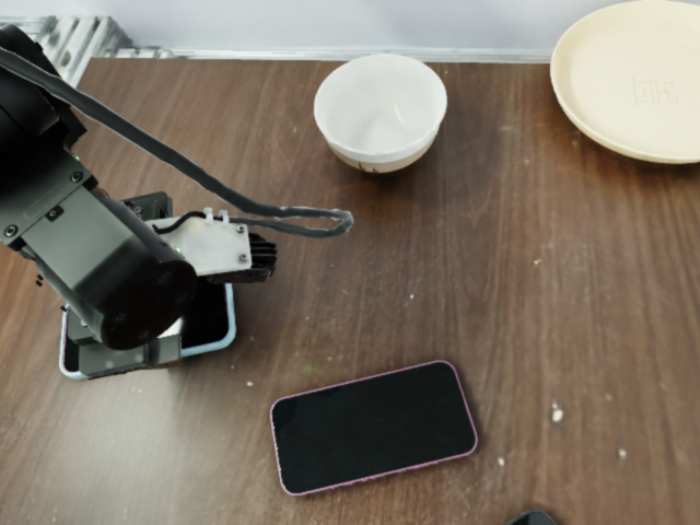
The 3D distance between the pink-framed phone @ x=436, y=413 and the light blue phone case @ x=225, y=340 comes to eighteen centimetres.
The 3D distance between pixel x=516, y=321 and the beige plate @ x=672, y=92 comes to twenty-eight centimetres.
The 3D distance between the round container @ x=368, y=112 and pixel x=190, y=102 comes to twenty centimetres.
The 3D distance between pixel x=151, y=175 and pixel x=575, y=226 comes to forty-one centimetres.
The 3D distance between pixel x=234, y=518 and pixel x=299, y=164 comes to thirty-two centimetres.
